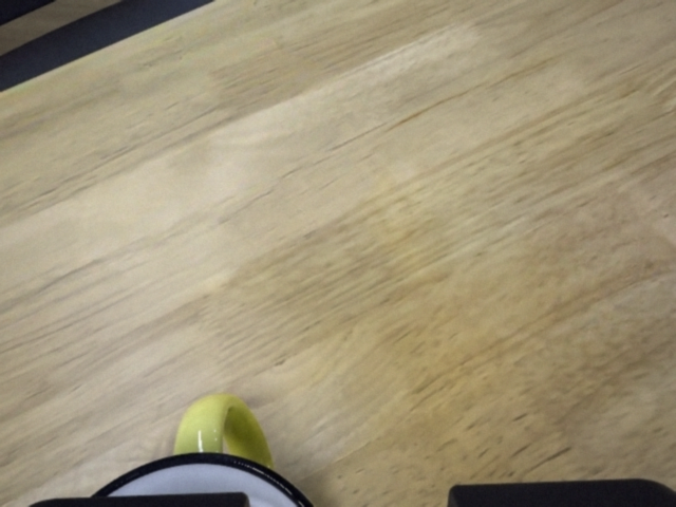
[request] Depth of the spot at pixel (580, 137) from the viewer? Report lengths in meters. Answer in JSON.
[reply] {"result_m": 0.303}
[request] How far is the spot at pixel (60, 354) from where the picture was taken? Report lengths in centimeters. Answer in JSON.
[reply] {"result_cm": 27.9}
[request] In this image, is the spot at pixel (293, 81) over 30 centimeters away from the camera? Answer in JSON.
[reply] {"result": true}
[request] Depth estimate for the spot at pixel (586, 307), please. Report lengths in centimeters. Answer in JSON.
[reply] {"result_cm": 25.4}
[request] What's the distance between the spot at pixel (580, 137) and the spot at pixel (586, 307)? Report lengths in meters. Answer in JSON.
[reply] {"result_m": 0.099}
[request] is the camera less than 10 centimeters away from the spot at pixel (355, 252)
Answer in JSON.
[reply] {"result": false}
